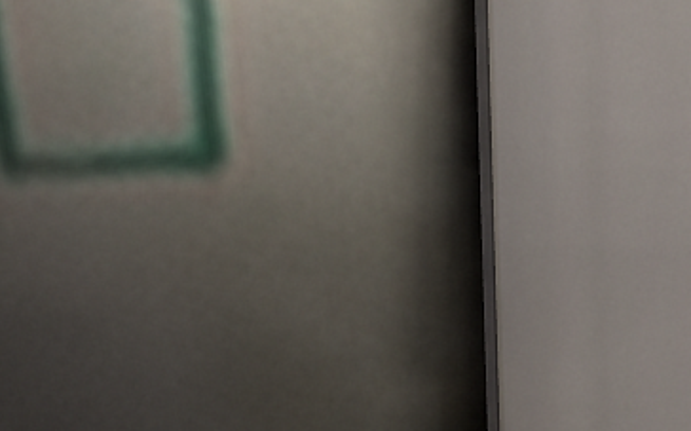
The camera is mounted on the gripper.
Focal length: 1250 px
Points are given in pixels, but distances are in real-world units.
how far apart the spot at column 488, row 228 and the spot at column 152, row 287
Looks like 47 millimeters.
Find the distance between the spot at column 6, row 243 and the camera.
About 165 millimeters.
Work out how far the spot at column 2, row 405 is from the camera's viewpoint.
About 170 millimeters.
